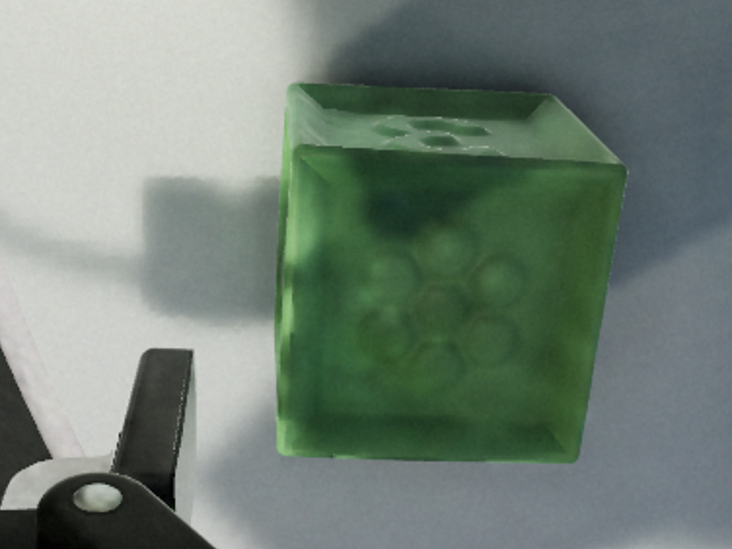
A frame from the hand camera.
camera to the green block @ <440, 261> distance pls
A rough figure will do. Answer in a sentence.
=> It's roughly 20 cm from the lens.
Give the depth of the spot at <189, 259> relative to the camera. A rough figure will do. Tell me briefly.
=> Depth: 25 cm.
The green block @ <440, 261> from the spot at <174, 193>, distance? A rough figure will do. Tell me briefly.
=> Just about 7 cm.
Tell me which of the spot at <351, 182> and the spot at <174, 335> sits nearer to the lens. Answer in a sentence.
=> The spot at <351, 182> is closer.
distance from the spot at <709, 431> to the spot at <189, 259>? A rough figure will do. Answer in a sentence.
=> That's roughly 12 cm.
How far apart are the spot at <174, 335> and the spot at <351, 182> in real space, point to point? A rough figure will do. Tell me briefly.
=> roughly 8 cm
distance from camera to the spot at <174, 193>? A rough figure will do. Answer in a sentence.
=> Its depth is about 24 cm.
